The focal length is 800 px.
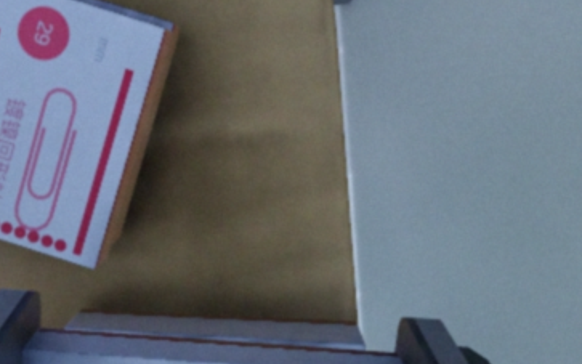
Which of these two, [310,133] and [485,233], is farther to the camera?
[485,233]

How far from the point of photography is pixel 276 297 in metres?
0.20

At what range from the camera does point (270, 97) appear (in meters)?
0.19

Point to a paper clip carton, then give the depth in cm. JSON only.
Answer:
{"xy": [37, 48], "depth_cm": 16.0}

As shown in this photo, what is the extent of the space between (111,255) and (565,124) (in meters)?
1.05

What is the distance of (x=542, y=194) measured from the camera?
1.16 metres

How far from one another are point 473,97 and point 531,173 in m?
0.14

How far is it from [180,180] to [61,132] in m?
0.04

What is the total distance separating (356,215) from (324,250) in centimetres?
96.6

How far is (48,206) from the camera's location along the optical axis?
6.44 inches

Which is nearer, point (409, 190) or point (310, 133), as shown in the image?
point (310, 133)

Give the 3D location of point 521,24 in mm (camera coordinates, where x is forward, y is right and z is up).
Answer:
(1134, 313, 214)

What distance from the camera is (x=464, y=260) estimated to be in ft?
3.84

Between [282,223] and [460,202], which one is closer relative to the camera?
[282,223]

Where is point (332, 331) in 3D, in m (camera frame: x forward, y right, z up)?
(0.186, 0.010, -0.035)

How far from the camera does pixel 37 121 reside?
0.16 meters

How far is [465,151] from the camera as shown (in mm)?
1152

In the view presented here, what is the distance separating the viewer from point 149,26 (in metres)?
0.16
